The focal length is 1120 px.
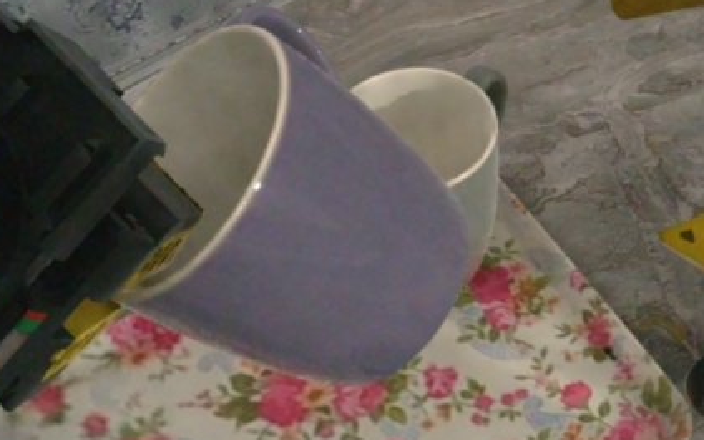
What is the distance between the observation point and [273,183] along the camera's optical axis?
289 mm

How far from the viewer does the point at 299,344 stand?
319 millimetres

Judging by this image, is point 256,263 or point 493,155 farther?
point 493,155

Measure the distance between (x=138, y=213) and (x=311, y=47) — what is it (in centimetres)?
12.5

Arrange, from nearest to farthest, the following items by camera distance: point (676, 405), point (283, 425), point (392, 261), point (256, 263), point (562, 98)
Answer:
point (256, 263), point (392, 261), point (676, 405), point (283, 425), point (562, 98)

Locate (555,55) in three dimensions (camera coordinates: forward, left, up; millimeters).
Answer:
(696, -127, 102)

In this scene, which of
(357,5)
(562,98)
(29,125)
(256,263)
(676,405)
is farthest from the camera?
(357,5)

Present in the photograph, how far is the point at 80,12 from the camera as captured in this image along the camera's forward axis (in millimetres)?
723

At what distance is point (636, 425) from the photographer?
1.705ft

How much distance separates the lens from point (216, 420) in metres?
0.553

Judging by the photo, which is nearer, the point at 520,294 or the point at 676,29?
the point at 520,294

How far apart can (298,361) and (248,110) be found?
86 millimetres

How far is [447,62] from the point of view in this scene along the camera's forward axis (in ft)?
2.310

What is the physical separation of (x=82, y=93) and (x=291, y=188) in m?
0.061

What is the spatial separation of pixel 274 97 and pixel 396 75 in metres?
0.198

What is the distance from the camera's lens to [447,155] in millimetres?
580

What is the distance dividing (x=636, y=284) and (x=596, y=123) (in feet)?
0.392

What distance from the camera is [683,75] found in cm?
67.1

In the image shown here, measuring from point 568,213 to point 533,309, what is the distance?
0.071m

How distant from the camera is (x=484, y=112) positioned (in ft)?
1.748

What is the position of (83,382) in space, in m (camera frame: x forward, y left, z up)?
(0.579, 0.135, -0.082)

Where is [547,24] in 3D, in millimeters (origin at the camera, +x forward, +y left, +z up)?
(716, -125, 125)

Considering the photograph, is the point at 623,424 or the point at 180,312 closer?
the point at 180,312
